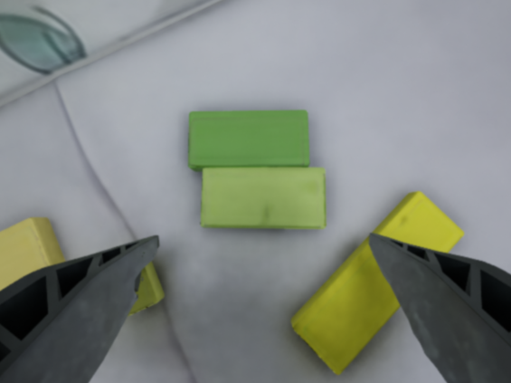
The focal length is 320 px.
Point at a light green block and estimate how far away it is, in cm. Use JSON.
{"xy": [247, 196], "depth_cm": 15.7}
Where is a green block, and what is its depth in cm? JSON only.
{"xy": [252, 146], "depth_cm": 15.9}
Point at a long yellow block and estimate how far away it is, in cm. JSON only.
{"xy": [358, 297], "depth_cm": 15.0}
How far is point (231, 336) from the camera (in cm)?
15.9
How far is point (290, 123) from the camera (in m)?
0.161
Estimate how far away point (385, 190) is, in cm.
17.0
